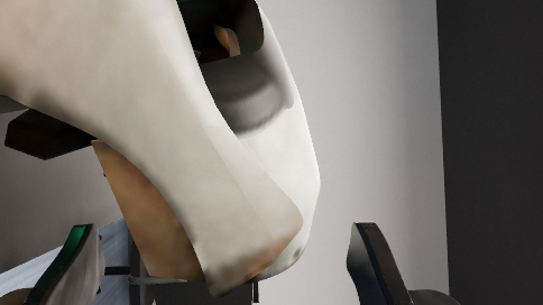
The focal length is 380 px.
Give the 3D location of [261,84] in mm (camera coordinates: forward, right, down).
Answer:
(147, -4, -26)

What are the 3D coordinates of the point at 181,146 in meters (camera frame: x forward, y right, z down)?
(0.096, -0.023, -0.002)

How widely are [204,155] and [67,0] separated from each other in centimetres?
4.8

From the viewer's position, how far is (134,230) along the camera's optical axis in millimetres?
131

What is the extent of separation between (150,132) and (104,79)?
0.056 feet

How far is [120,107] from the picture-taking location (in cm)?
8.5

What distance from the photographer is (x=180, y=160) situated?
9.8 centimetres

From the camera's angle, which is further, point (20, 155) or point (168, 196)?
point (20, 155)

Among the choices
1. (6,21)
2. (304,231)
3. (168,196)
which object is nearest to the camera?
(6,21)

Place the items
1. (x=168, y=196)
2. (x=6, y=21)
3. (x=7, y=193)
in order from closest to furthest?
(x=6, y=21)
(x=168, y=196)
(x=7, y=193)

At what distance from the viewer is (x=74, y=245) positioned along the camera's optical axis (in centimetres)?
11.1

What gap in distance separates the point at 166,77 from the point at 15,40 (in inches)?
1.23

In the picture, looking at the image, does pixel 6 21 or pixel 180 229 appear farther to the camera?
pixel 180 229

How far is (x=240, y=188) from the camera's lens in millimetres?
112

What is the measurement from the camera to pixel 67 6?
6.9cm

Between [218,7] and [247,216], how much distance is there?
139mm

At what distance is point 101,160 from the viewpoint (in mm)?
113

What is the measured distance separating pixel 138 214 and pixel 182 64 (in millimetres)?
65

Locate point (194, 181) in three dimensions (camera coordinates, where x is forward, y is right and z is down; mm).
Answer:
(104, -22, 8)

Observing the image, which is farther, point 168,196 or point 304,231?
point 304,231

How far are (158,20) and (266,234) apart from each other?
82 mm

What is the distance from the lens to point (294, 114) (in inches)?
6.51

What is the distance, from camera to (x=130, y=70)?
8.0cm
